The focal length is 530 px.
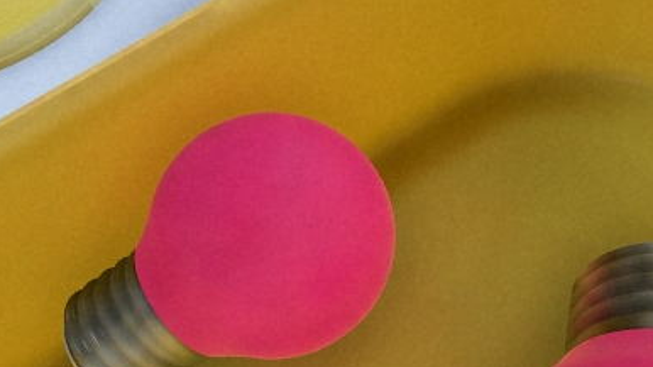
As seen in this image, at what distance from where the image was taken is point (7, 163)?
0.276 ft

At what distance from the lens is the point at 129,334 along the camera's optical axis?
0.281 feet

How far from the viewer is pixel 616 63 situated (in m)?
0.13

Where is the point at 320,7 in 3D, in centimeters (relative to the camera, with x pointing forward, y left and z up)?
(10.1, 0.1, 3.1)

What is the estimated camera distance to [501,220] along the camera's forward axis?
0.11m

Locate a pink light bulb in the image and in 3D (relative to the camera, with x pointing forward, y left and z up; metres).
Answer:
[215, 268], at (0.074, 0.016, -0.012)

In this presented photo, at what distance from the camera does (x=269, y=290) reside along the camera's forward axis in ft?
0.24

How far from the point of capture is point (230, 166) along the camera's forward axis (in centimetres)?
7.7

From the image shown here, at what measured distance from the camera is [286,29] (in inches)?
3.92

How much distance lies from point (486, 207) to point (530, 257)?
1.5 cm

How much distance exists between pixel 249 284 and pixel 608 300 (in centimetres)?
5.1

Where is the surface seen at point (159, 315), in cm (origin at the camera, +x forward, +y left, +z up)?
(8.3, 2.7, -2.2)

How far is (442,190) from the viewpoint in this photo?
121mm

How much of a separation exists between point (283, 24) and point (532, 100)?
6.7cm
